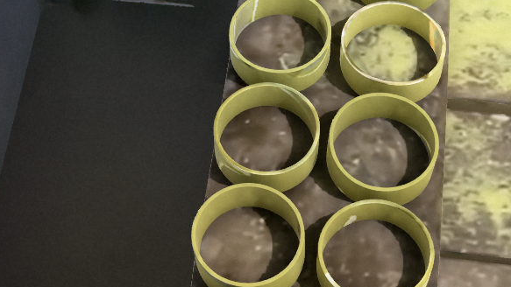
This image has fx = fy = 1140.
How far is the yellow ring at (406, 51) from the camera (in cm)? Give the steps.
Physical size ≈ 5.1 cm
Endpoints: (341, 43), (444, 56)
Size in pixels = √((444 − 341)² + (56 − 43)²) = 104 px
Depth = focal length × physical size / size in pixels = 1140 × 5.1 / 104 = 55.9 cm
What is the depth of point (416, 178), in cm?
52.6
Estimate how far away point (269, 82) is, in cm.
55.9
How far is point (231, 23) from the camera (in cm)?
57.9
